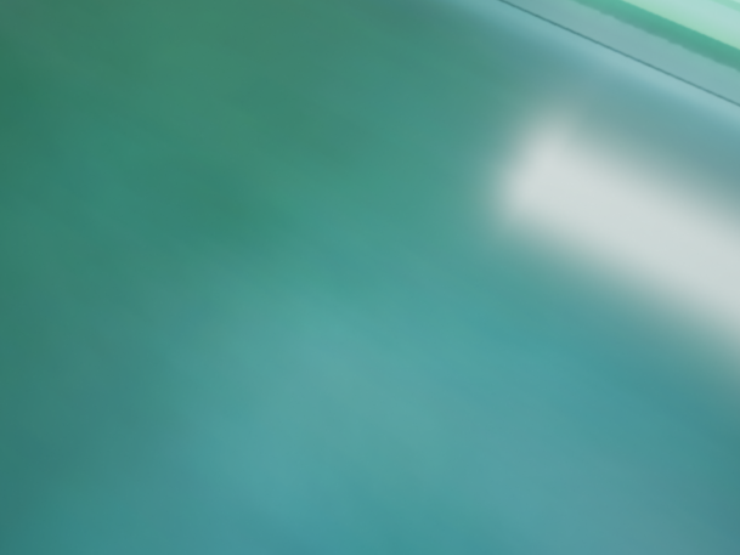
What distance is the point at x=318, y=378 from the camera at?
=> 19.8 cm.
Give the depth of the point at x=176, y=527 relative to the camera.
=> 17.9 cm.
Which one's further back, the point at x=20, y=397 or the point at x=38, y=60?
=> The point at x=38, y=60.
